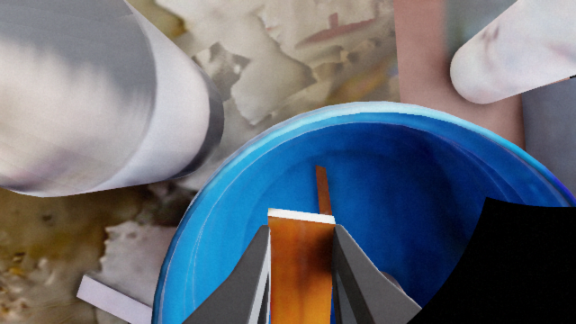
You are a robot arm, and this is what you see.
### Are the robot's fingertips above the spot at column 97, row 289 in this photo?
Yes.

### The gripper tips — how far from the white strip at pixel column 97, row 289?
About 23.4 centimetres.

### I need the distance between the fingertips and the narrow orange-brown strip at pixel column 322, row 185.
About 14.6 centimetres.

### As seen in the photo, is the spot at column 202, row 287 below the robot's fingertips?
Yes.

